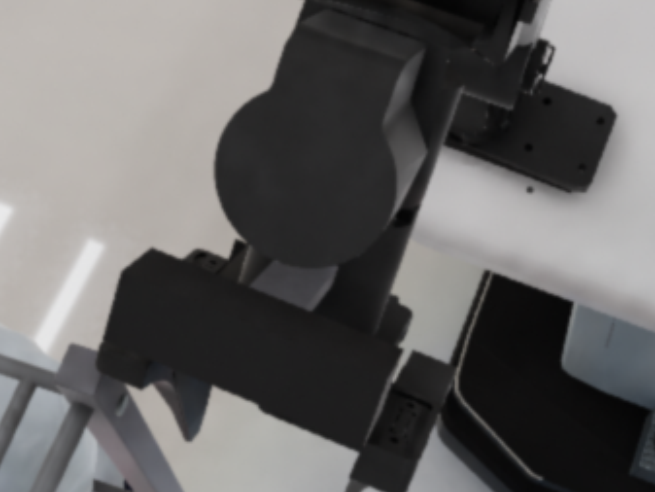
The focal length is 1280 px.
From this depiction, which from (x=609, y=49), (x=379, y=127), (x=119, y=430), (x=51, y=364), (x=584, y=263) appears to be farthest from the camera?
(x=609, y=49)

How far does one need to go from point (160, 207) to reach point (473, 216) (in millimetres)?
879

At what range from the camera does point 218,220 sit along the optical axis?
170.9cm

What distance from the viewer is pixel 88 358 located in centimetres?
52.2

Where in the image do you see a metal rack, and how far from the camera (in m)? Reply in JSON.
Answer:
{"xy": [119, 421], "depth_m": 0.573}

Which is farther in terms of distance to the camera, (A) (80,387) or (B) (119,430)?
(B) (119,430)

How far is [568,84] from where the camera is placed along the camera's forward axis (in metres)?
0.937

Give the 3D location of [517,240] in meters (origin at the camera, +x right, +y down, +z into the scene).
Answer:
(0.133, -0.004, 0.895)

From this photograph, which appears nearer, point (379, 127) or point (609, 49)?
point (379, 127)

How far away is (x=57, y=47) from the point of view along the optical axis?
1807 mm

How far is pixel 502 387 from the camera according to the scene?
1.483m

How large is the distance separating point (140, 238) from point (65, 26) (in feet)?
1.145

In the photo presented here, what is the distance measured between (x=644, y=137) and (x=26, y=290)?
981 millimetres

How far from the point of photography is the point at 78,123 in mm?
1762

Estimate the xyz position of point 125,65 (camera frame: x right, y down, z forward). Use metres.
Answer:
(-0.284, -0.254, 1.797)

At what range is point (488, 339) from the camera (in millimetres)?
1505

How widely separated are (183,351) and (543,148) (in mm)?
537

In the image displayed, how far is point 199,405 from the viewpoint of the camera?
22.30 inches
